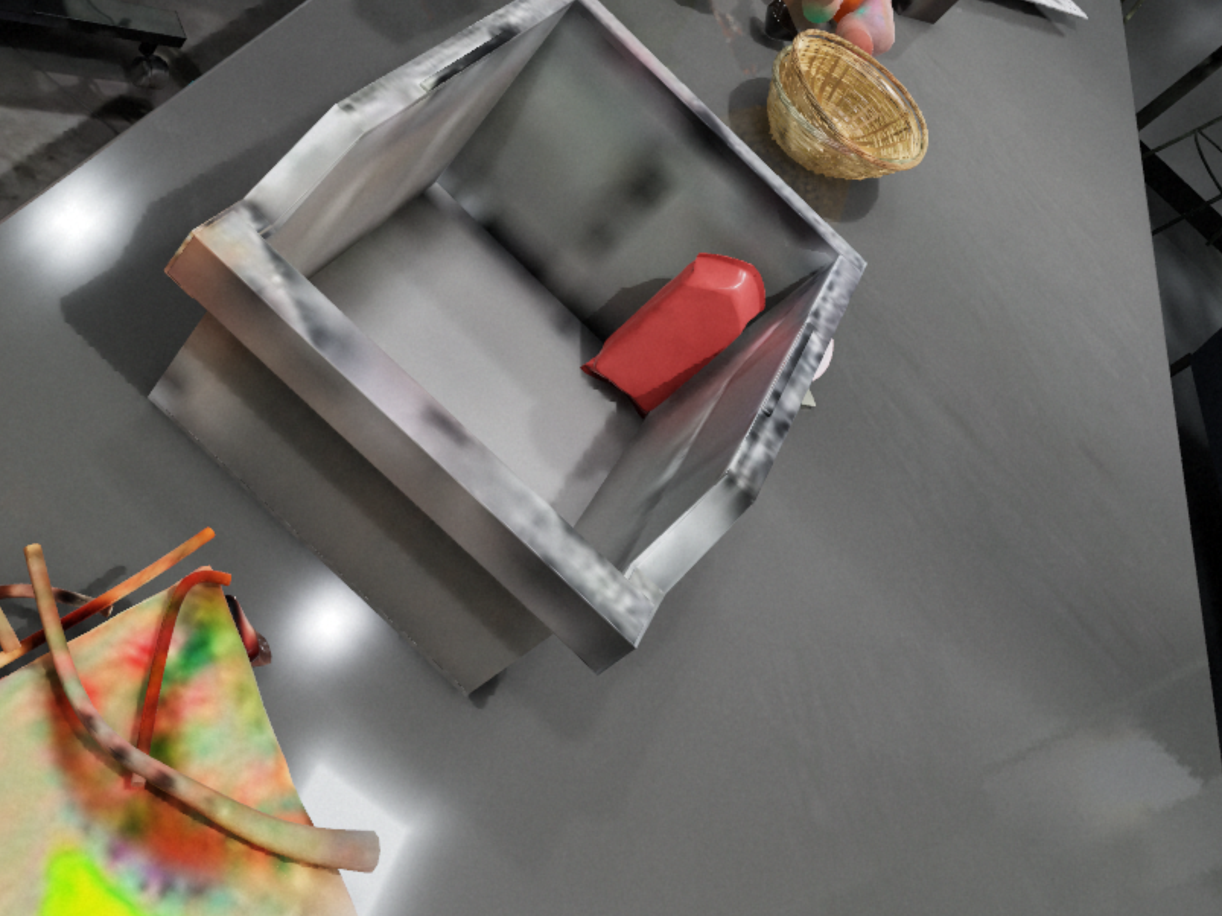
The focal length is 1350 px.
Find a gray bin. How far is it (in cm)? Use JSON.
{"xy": [478, 320], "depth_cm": 87.2}
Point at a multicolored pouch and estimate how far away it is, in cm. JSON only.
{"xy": [25, 842], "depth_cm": 45.1}
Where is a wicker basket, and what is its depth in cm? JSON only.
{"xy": [878, 111], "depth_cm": 143.5}
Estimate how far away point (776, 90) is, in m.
1.27
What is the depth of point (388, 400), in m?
0.61
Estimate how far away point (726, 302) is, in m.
0.83
